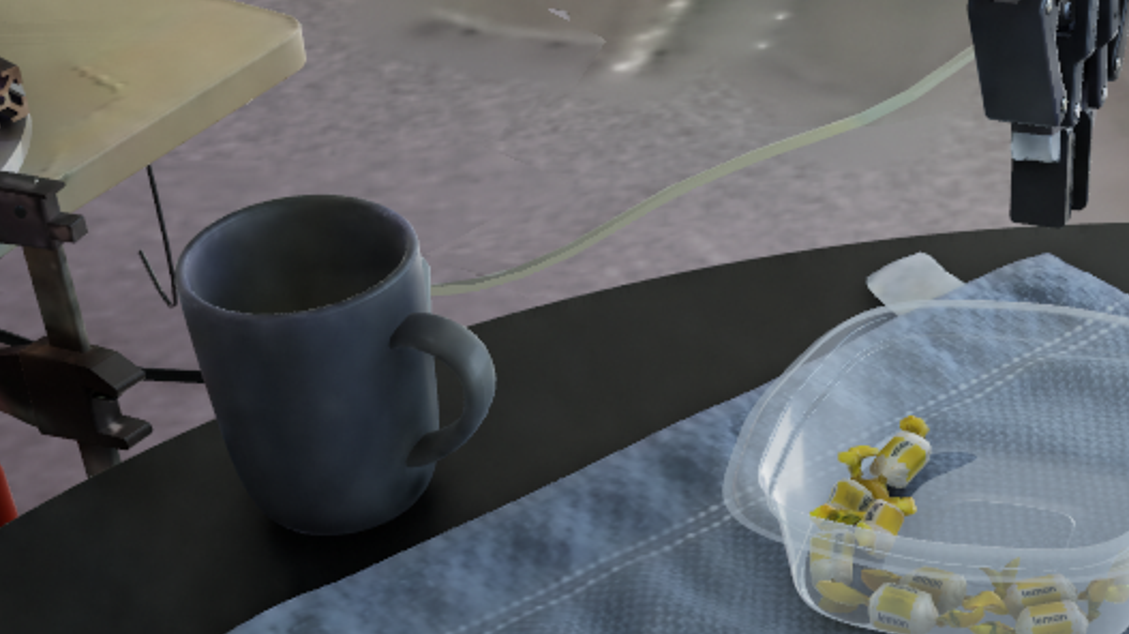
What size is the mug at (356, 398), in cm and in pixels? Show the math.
Real size ≈ 12.8 cm
Endpoints: (281, 197), (400, 513)
Apparent size = √((400 − 281)² + (513 − 197)²) = 338 px
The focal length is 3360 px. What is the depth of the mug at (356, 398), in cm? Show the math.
Distance = focal length × real size ÷ apparent size = 3360 × 12.8 ÷ 338 = 127.2 cm
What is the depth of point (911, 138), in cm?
303.4
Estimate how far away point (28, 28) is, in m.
1.608
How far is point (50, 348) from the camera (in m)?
1.431
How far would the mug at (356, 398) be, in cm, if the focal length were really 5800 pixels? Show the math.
Distance = focal length × real size ÷ apparent size = 5800 × 12.8 ÷ 338 = 219.6 cm
